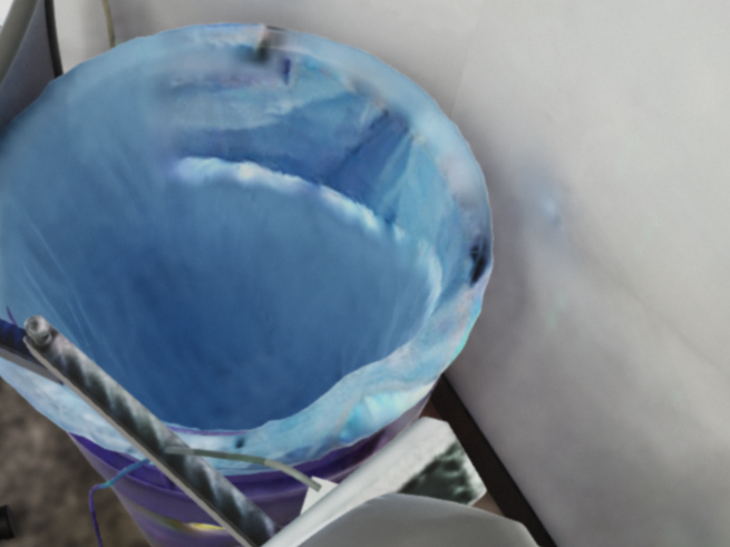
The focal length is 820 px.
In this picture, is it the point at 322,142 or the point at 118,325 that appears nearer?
the point at 322,142

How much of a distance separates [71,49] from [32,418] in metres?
0.710

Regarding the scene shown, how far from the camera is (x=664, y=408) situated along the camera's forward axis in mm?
972

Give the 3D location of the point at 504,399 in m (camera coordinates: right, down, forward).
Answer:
(0.227, 0.206, 1.351)

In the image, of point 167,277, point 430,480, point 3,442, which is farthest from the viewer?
point 3,442

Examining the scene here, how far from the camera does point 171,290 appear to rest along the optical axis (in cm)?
122.7

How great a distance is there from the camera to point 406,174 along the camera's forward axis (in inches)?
38.16

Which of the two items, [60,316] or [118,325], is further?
[118,325]

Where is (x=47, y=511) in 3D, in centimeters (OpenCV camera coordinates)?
(-56.9, 42.7, 145.5)

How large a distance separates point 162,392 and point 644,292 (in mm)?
756

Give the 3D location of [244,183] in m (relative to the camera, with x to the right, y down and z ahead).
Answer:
(-0.164, -0.123, 1.118)

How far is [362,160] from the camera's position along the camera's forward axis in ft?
3.337

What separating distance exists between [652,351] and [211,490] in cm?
60.9

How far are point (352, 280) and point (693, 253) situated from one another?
1.623 feet

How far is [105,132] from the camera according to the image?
94.6 centimetres

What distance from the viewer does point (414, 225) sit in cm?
97.3

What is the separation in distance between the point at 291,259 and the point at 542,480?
54.7 centimetres

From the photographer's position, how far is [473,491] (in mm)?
435

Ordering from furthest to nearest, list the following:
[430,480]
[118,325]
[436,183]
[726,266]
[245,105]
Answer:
[118,325] → [245,105] → [436,183] → [726,266] → [430,480]

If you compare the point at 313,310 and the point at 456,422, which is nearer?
the point at 313,310

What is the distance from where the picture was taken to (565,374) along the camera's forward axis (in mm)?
1145

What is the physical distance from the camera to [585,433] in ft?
3.805

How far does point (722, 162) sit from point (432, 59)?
0.432m
